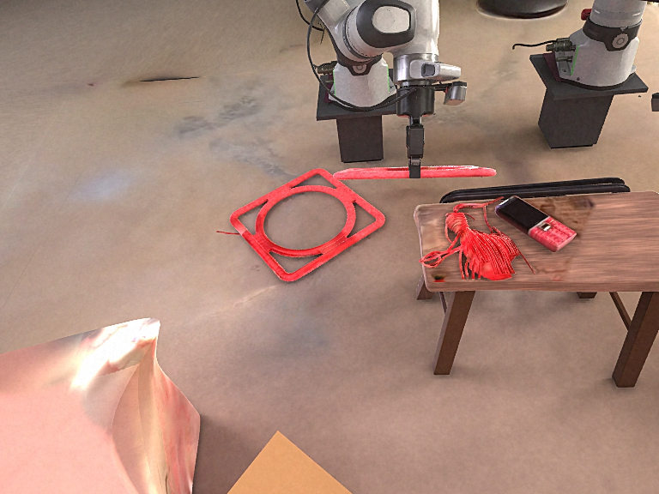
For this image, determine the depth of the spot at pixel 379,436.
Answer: 33.5in
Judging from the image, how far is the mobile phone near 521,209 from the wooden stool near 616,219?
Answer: 6.0in
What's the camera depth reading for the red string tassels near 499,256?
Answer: 27.7in
